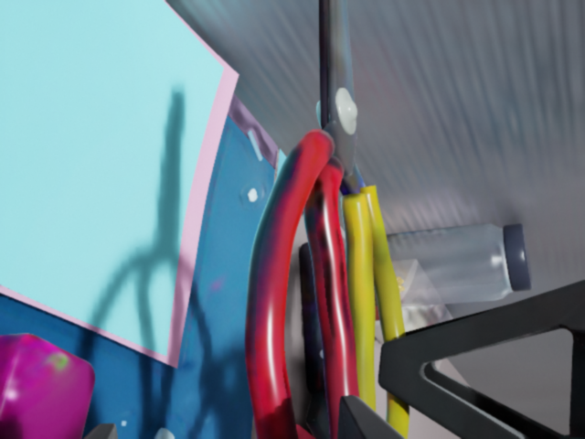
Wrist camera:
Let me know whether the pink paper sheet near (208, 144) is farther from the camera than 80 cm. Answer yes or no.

No

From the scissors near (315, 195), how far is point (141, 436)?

21.7 cm

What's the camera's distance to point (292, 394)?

49.7 cm

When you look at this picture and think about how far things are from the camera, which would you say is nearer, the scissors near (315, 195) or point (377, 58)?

The scissors near (315, 195)

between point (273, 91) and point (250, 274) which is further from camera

Point (273, 91)

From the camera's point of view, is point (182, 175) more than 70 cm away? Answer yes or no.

No

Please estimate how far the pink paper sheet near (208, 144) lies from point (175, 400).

16.5 cm

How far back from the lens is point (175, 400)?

35.2 cm

